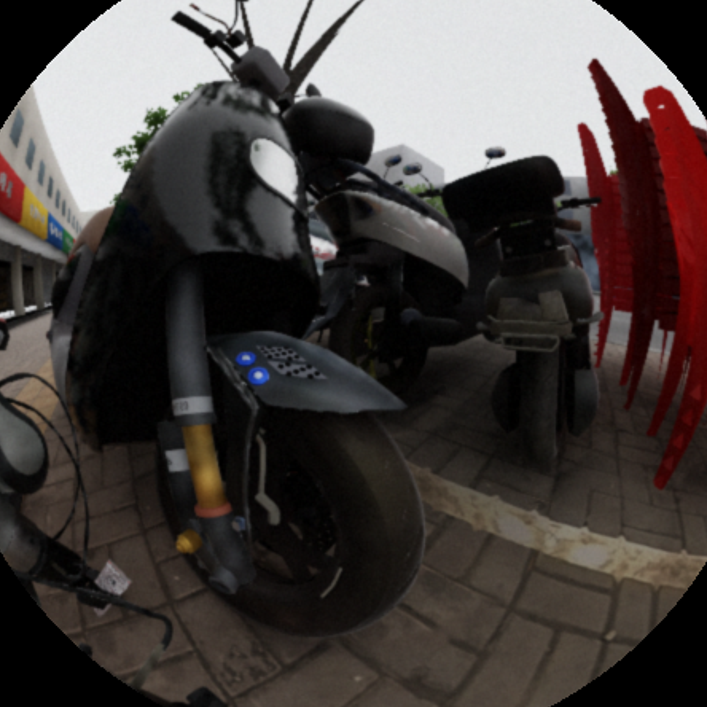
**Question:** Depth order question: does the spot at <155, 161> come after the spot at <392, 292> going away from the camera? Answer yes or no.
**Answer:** no

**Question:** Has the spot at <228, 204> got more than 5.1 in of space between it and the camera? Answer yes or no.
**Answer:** yes

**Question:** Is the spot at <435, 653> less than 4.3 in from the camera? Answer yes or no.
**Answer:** no

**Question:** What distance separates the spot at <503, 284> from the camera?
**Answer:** 22.3 in

